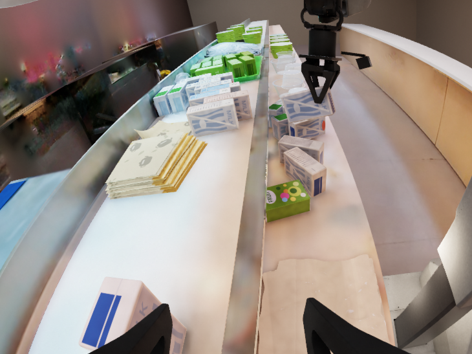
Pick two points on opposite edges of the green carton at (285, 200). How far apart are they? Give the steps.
Real span ~ 7.2 cm
Edge pixels: (281, 183), (290, 216)
Span in pixels = sqrt((290 - 281)**2 + (216 - 183)**2) = 34 px
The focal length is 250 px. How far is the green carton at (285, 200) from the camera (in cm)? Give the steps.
Distance from the camera = focal length * real span / span in pixels = 250 * 7.2 / 34 = 52.9 cm
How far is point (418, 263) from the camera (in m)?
1.099
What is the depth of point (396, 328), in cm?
69.8
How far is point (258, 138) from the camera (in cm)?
50.2
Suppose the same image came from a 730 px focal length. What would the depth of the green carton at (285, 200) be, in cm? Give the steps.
Distance from the camera = focal length * real span / span in pixels = 730 * 7.2 / 34 = 154.6 cm
